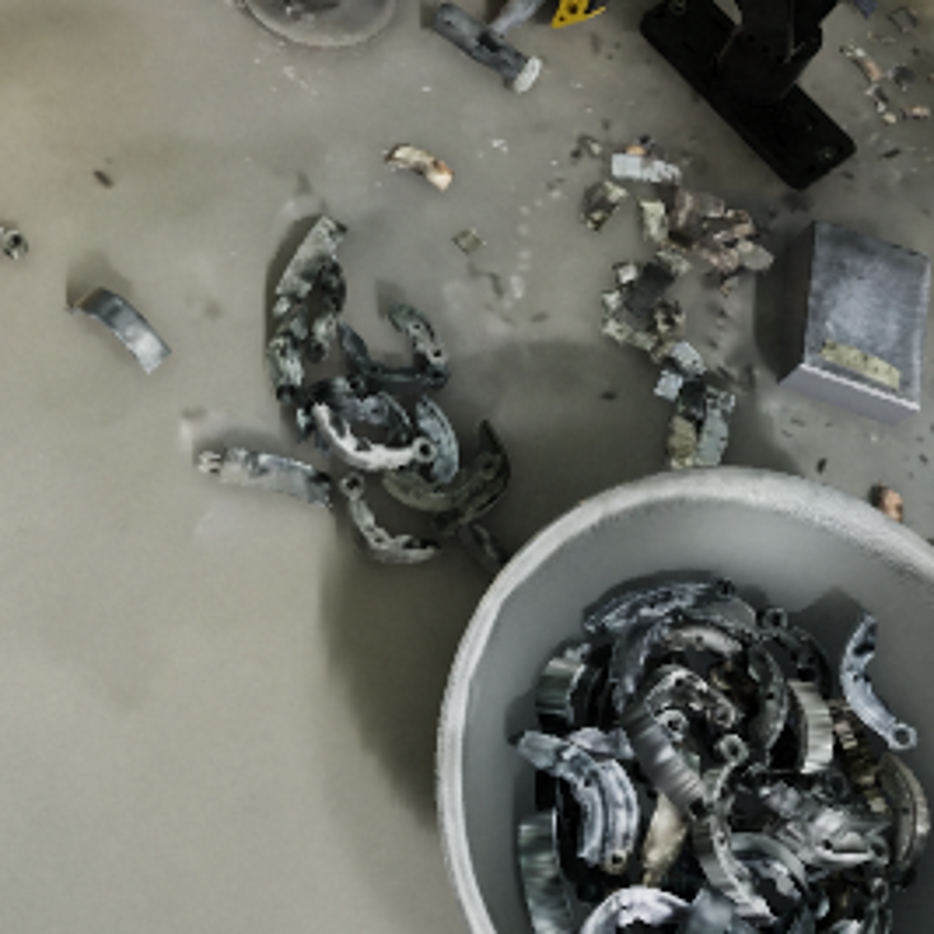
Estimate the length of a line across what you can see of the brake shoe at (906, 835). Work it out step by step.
Actual size ≈ 7.0 cm
Edge pixels: (906, 762), (906, 887)
Size in pixels = 887 - 762 = 125 px
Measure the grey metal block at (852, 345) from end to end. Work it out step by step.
Actual size ≈ 13.6 cm
Edge pixels: (846, 409), (865, 235)
Size in pixels = √((865 - 846)² + (409 - 235)²) = 175 px
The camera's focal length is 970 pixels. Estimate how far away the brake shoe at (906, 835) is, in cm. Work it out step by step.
Distance from the camera = focal length · actual size / size in pixels = 970 · 7.0 / 125 = 54.3 cm
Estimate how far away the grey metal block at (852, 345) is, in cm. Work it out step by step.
Distance from the camera = focal length · actual size / size in pixels = 970 · 13.6 / 175 = 75.4 cm
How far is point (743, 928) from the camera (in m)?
0.550
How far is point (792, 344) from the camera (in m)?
0.707
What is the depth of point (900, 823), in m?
0.576
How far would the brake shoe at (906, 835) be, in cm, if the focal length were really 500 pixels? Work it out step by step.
Distance from the camera = focal length · actual size / size in pixels = 500 · 7.0 / 125 = 28.0 cm
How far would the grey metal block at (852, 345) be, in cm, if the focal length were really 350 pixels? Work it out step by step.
Distance from the camera = focal length · actual size / size in pixels = 350 · 13.6 / 175 = 27.2 cm
